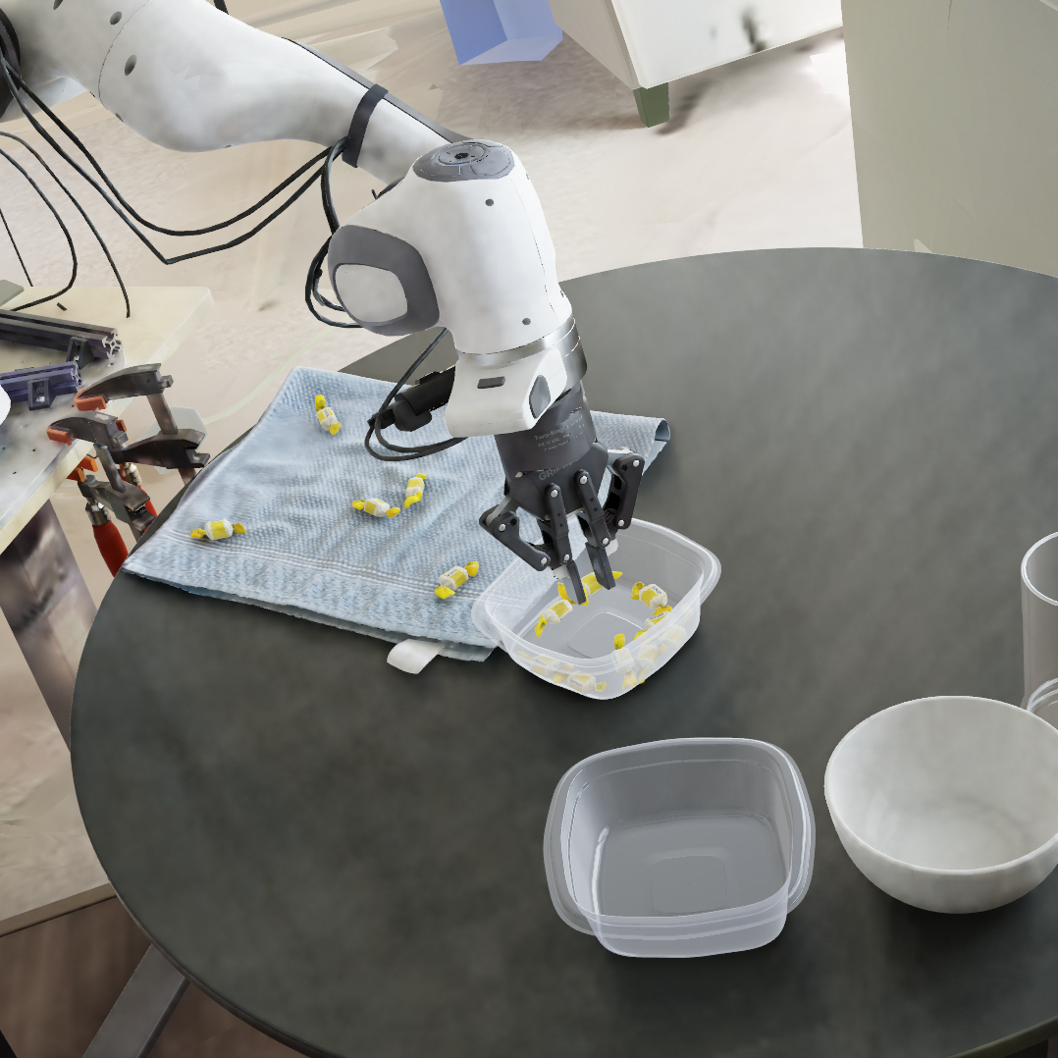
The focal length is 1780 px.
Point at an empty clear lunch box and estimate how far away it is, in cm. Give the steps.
Position in the image: (738, 821)
Opposite edges: (543, 847), (814, 847)
Apparent size = 814 - 543 = 271 px
Actual size: about 18.0 cm
Distance = focal length * actual size / apparent size = 1780 * 18.0 / 271 = 118.2 cm
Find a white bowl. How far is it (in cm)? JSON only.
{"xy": [963, 762], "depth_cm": 122.0}
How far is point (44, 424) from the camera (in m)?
1.87
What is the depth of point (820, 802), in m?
1.26
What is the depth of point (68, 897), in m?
2.44
